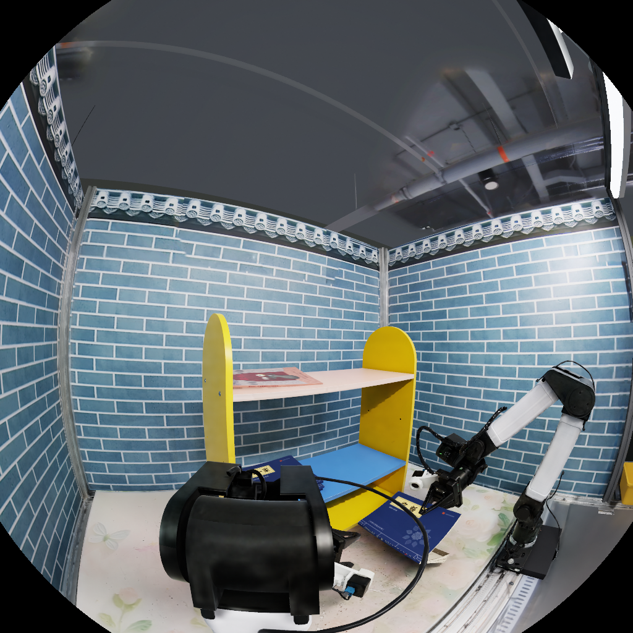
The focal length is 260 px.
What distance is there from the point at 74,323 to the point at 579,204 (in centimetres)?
153.3

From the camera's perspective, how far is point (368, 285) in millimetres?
1131

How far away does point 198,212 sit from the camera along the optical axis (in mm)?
735

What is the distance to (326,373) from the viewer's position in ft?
2.271

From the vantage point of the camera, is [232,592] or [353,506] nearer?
[232,592]

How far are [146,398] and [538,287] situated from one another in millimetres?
1232

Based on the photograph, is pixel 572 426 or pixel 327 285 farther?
pixel 327 285

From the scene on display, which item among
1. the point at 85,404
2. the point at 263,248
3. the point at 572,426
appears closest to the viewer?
the point at 572,426

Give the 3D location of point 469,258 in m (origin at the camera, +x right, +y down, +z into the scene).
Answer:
(0.553, -0.209, 0.813)

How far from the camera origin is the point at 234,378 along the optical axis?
0.477m

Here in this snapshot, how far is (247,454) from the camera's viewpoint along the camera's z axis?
2.554 ft

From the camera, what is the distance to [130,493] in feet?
1.668

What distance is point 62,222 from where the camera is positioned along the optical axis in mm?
408

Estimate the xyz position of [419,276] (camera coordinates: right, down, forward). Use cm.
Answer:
(42.6, -16.5, 101.0)

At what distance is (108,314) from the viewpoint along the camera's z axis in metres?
0.574

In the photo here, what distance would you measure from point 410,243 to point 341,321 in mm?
465

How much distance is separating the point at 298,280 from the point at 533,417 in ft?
2.694
